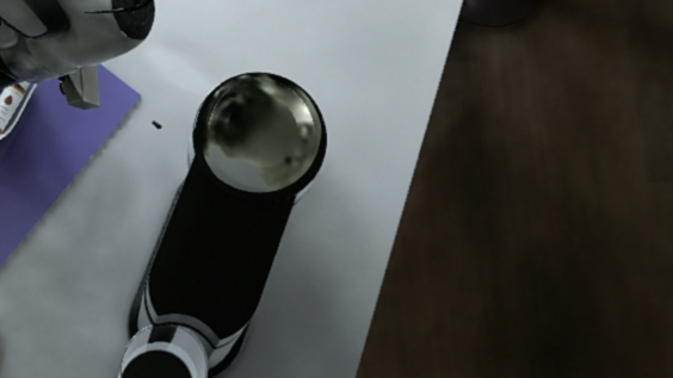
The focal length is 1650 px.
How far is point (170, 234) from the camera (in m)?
1.69
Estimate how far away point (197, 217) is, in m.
1.69
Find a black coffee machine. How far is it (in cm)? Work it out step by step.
Position in the image: (234, 144)
Opposite edges: (178, 325), (285, 77)
Size in the image = √((285 - 178)² + (325 - 77)²) = 270 px
Real size ≈ 28.1 cm
Distance = focal length × real size / size in the image = 1650 × 28.1 / 270 = 171.7 cm
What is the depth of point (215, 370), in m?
1.95
